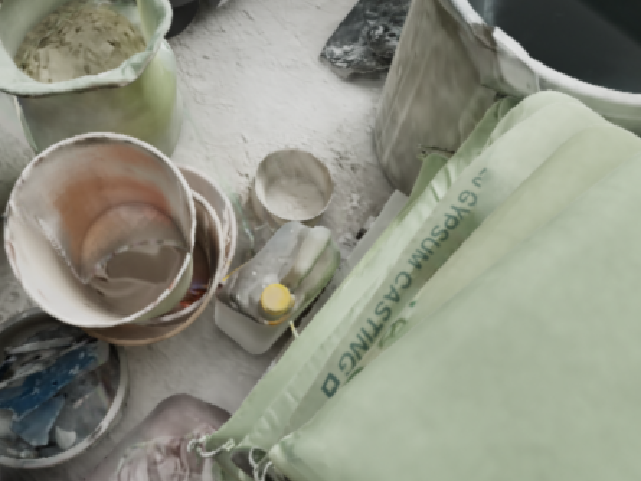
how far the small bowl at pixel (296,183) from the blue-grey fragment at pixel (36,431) 27 in or so.
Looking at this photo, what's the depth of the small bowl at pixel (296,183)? 58 in or so.
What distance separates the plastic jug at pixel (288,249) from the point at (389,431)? Best guess: 22 in.
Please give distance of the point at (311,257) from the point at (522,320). Roughly 19 in.
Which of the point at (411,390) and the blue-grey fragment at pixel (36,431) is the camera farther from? The blue-grey fragment at pixel (36,431) is farther.
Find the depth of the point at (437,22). The point at (437,22) sits about 42 in away.
